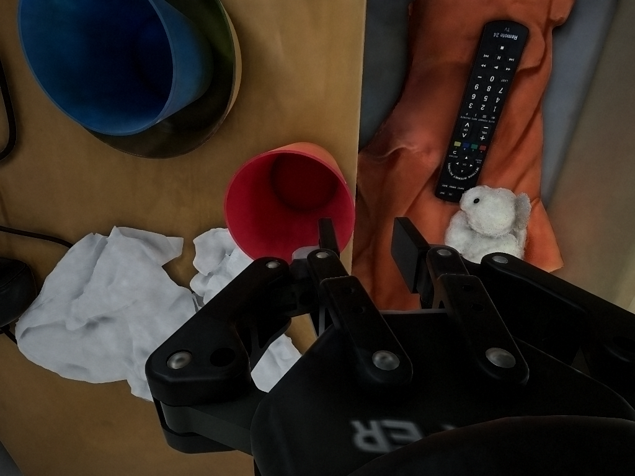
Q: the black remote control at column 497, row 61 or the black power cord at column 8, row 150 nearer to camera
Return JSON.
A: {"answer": "black power cord"}
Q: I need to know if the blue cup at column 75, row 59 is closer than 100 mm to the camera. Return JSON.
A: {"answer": false}
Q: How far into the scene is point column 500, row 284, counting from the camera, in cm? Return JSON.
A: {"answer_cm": 11.9}
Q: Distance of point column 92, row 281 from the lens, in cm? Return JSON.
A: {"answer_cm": 29.4}
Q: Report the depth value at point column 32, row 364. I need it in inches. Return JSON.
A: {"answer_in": 15.5}
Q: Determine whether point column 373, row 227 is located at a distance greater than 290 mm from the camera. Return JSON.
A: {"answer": true}
